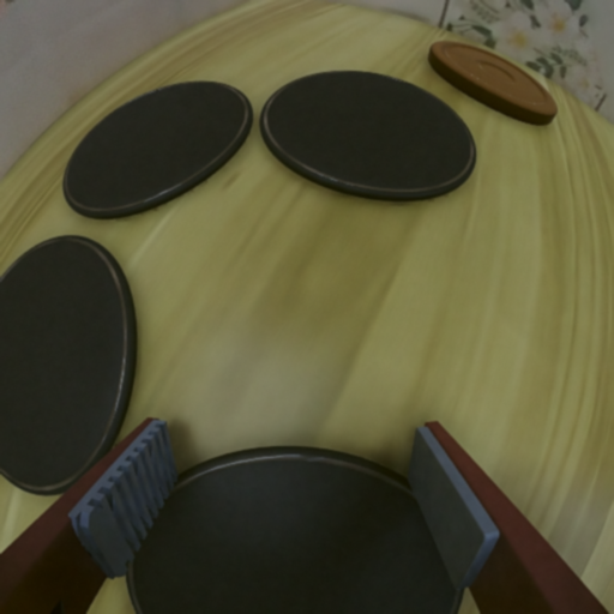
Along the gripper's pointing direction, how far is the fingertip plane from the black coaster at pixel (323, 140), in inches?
2.4 inches
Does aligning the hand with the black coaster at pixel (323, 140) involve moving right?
yes
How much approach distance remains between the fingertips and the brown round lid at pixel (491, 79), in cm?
10.0 centimeters
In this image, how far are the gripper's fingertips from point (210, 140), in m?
0.131 meters
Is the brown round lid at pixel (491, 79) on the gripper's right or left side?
right
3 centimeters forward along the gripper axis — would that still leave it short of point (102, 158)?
yes
